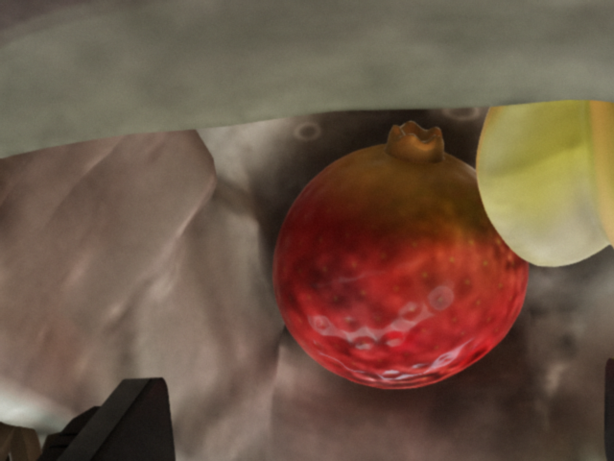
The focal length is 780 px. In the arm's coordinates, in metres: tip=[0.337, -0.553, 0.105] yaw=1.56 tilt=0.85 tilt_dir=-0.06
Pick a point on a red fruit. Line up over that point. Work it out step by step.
Red fruit: at (395, 251)
Where the gripper would land: (393, 19)
Error right in the image: about 0.001 m
Error up in the image: about -0.029 m
Image right, in the arm's axes = (cos(yaw), sin(yaw)) = (cos(1.56), sin(1.56)) = (0.011, 1.000)
Image up, in the arm's axes = (-sin(yaw), cos(yaw)) = (-1.000, 0.011)
Move = error right * image right + error up * image up = 0.001 * (0.011, 1.000) + (-0.029) * (-1.000, 0.011) = (0.029, 0.001) m
Goal = tip + move = (0.337, -0.553) + (0.029, 0.001) = (0.366, -0.552) m
Length of the move = sqrt(0.029^2 + 0.001^2) = 0.029 m
Lined up to begin with (within 0.02 m)? 0.029 >= 0.02, so no
